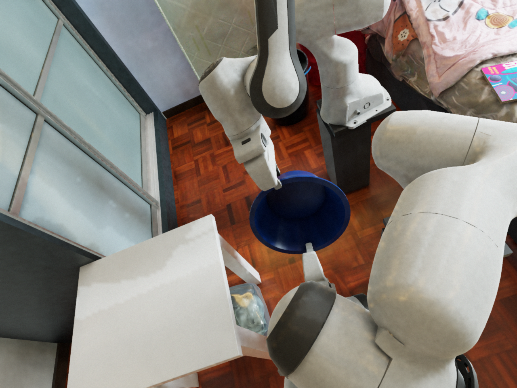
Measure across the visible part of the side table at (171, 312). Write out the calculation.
True size ≈ 65.2 cm
Edges: (71, 350), (260, 279)
Apparent size = √((260 - 71)² + (350 - 279)²) = 202 px
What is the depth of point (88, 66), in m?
1.425
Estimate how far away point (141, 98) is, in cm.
177.2
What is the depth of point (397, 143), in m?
0.422
